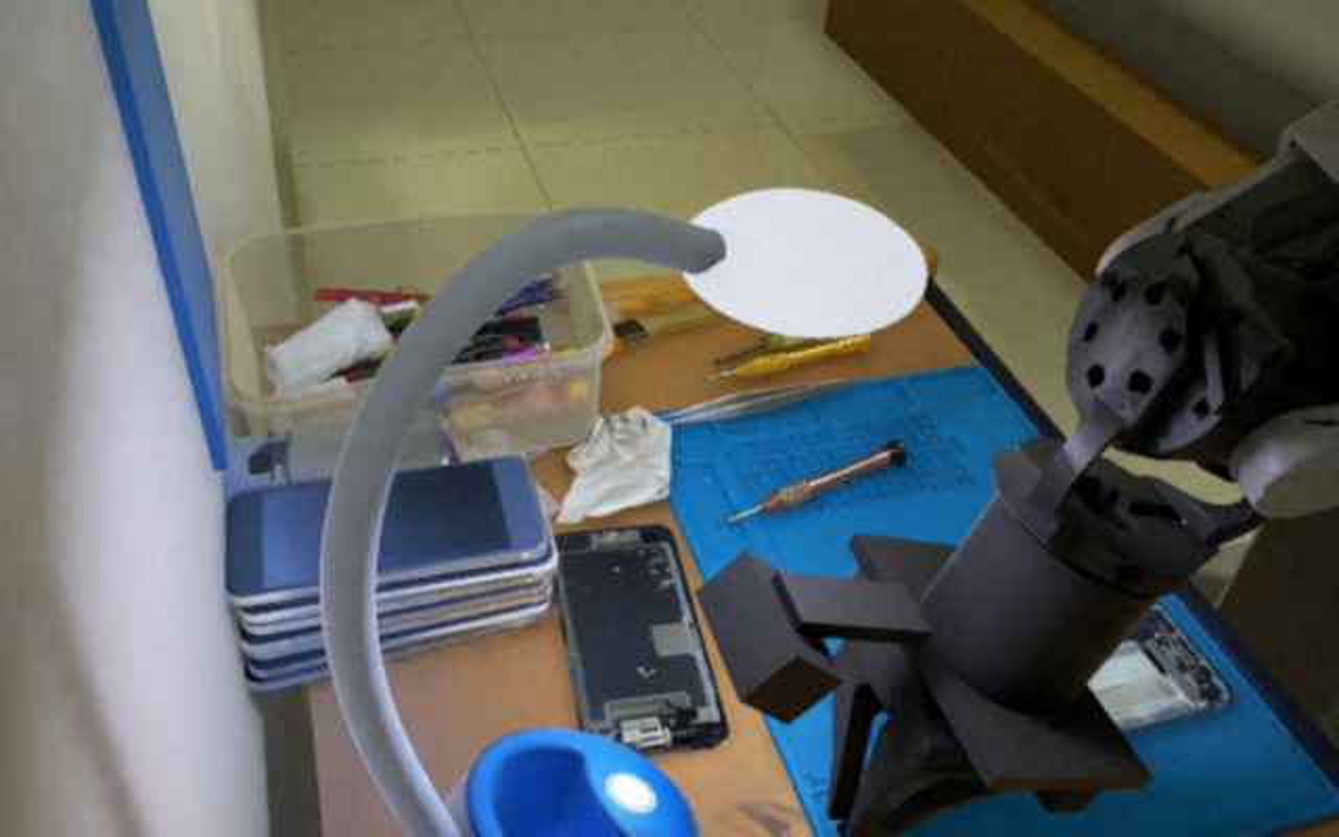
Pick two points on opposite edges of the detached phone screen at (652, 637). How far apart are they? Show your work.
Physical size ≈ 6.6 cm
Opposite edges: (565, 653), (700, 629)
Apparent size = sqrt((700 - 565)^2 + (653 - 629)^2) = 137 px
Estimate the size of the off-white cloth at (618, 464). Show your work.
Physical size ≈ 5.4 cm
Opposite edges: (569, 464), (668, 464)
Apparent size = 668 - 569 = 99 px
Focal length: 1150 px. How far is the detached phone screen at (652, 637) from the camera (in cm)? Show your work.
Distance = focal length * physical size / apparent size = 1150 * 6.6 / 137 = 55.4 cm
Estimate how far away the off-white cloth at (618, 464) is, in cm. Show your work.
Distance = focal length * physical size / apparent size = 1150 * 5.4 / 99 = 62.7 cm
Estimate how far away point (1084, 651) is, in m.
0.344
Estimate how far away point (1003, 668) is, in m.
0.351
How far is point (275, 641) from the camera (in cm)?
49.0
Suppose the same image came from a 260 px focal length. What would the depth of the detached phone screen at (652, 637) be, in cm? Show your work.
Distance = focal length * physical size / apparent size = 260 * 6.6 / 137 = 12.5 cm
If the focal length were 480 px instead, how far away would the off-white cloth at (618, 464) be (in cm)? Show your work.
Distance = focal length * physical size / apparent size = 480 * 5.4 / 99 = 26.2 cm
